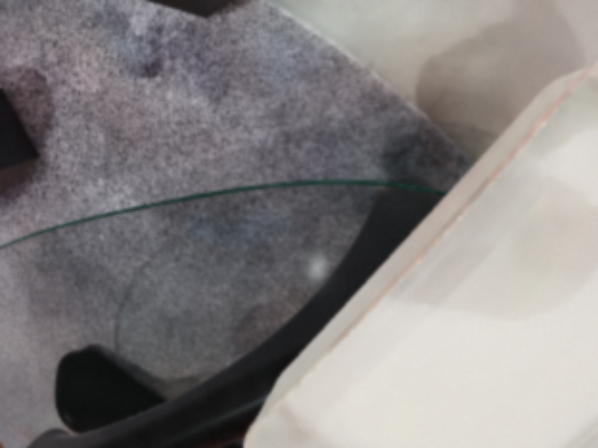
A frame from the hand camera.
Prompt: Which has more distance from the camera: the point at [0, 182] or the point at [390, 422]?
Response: point at [0, 182]

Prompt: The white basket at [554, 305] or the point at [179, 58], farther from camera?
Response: point at [179, 58]

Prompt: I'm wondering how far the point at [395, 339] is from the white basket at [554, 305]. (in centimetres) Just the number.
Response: 11.6

